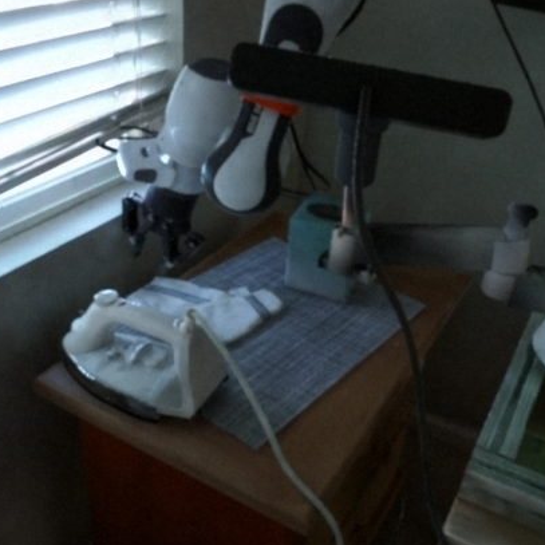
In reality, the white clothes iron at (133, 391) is 0.200 m wide.
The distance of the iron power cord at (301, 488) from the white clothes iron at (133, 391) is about 0.248 m.
